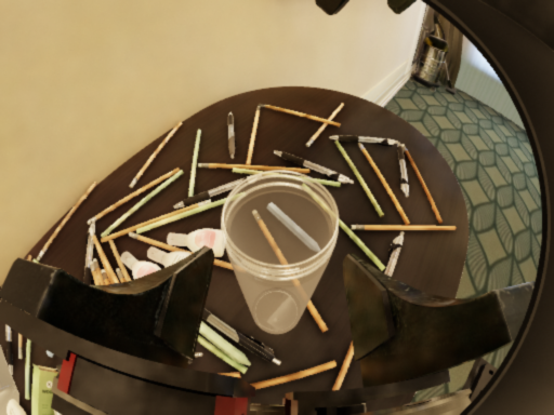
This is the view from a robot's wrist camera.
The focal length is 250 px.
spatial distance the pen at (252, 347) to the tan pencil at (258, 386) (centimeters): 4.5
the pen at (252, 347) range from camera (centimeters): 23.7
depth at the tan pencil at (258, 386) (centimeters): 21.4
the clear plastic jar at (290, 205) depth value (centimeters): 15.2
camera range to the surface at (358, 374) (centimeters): 22.5
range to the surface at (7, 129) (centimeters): 19.8
